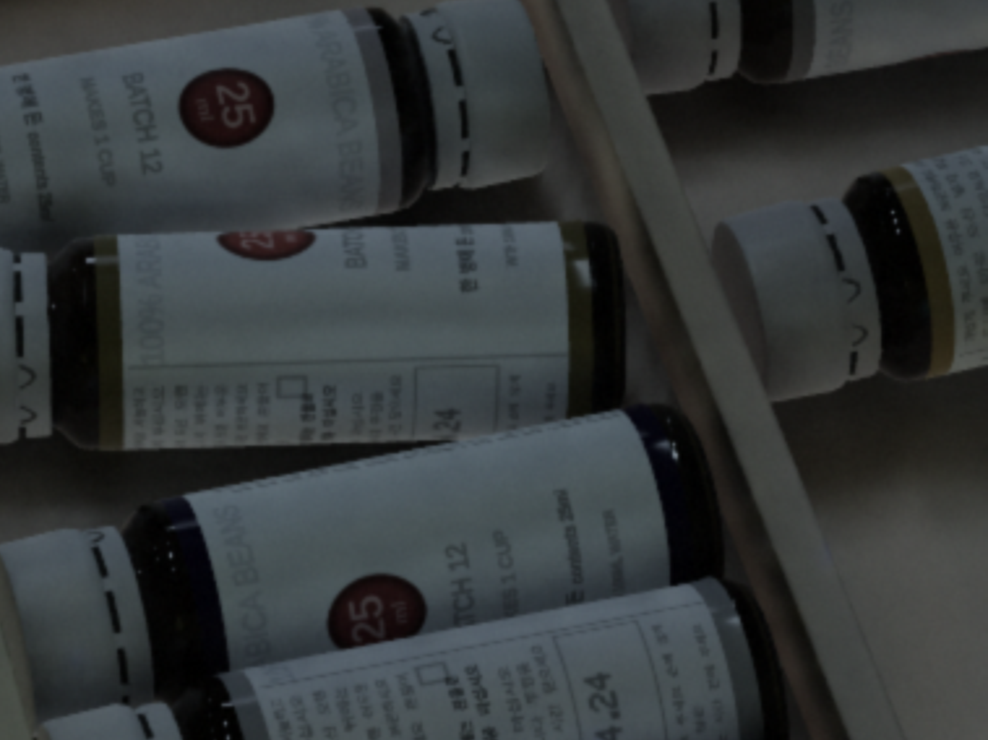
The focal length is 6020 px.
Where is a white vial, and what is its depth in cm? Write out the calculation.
Location: (162, 345)
Opposite edges: (50, 345), (625, 326)
Size in pixels = √((625 − 50)² + (345 − 326)²) = 575 px
Actual size ≈ 6.4 cm
Depth = focal length × actual size / size in pixels = 6020 × 6.4 / 575 = 67.0 cm
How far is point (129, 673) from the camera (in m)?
0.648
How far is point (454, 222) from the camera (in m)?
0.709
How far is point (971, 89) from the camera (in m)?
0.722
